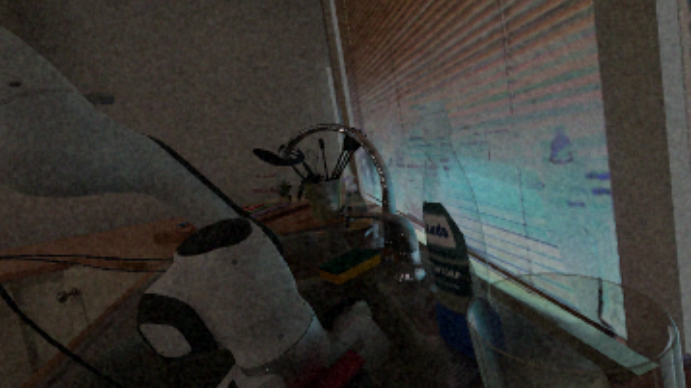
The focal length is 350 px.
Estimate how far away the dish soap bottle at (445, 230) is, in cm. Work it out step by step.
Physical size ≈ 6.0 cm
Edge pixels: (424, 233), (482, 225)
Size in the image = √((482 - 424)² + (233 - 225)²) = 59 px
Depth = focal length × physical size / size in the image = 350 × 6.0 / 59 = 35.6 cm
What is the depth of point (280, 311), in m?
0.335
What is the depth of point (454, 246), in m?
0.330
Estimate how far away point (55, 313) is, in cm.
112.2
